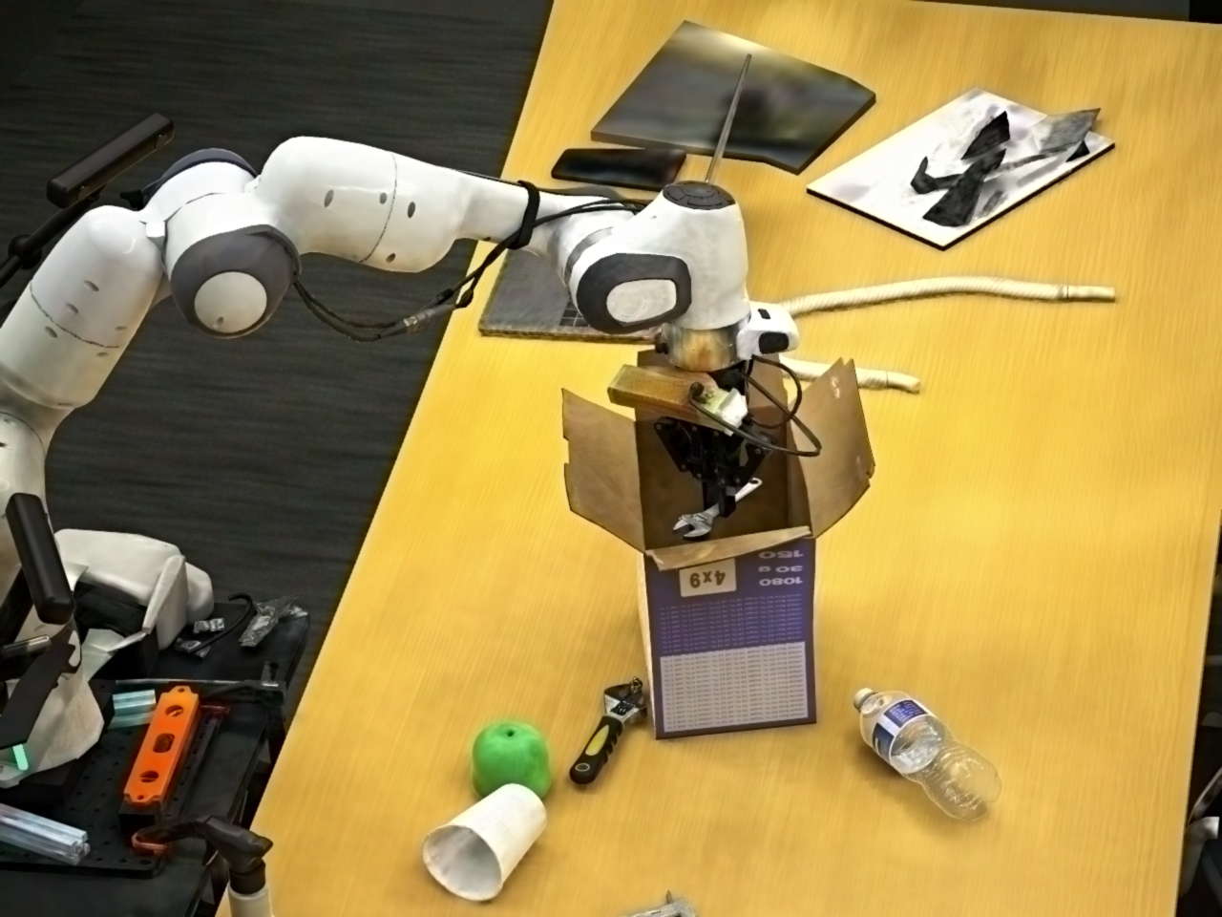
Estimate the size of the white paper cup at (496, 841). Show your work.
True size ≈ 12.8 cm
Edges: (436, 880), (545, 811)
Size in the image = sqrt((545 - 436)^2 + (880 - 811)^2) = 129 px
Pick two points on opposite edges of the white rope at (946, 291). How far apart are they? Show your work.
True size ≈ 34.2 cm
Edges: (785, 300), (1075, 285)
Size in the image = sqrt((1075 - 785)^2 + (300 - 285)^2) = 290 px
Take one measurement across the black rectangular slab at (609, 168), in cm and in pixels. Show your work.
True size ≈ 16.0 cm
Edges: (552, 168), (679, 170)
Size in the image = sqrt((679 - 552)^2 + (170 - 168)^2) = 127 px
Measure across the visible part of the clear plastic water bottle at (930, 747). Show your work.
True size ≈ 6.6 cm
Edges: (905, 777), (948, 727)
Size in the image = sqrt((948 - 905)^2 + (777 - 727)^2) = 66 px
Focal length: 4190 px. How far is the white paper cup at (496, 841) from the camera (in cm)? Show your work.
Depth = focal length * true size / size in the image = 4190 * 12.8 / 129 = 415.8 cm
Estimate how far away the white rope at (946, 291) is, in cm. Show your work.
Depth = focal length * true size / size in the image = 4190 * 34.2 / 290 = 494.1 cm
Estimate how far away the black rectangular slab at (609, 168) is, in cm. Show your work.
Depth = focal length * true size / size in the image = 4190 * 16.0 / 127 = 527.9 cm
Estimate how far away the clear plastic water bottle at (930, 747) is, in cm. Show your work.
Depth = focal length * true size / size in the image = 4190 * 6.6 / 66 = 419.0 cm
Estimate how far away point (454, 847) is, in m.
4.104
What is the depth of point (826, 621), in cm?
442.5
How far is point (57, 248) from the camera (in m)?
3.946
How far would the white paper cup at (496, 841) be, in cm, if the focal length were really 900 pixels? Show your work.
Depth = focal length * true size / size in the image = 900 * 12.8 / 129 = 89.3 cm
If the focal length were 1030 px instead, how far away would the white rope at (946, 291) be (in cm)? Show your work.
Depth = focal length * true size / size in the image = 1030 * 34.2 / 290 = 121.5 cm
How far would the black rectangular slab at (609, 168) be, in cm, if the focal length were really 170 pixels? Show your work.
Depth = focal length * true size / size in the image = 170 * 16.0 / 127 = 21.4 cm
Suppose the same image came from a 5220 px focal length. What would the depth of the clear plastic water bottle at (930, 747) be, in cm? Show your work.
Depth = focal length * true size / size in the image = 5220 * 6.6 / 66 = 522.0 cm
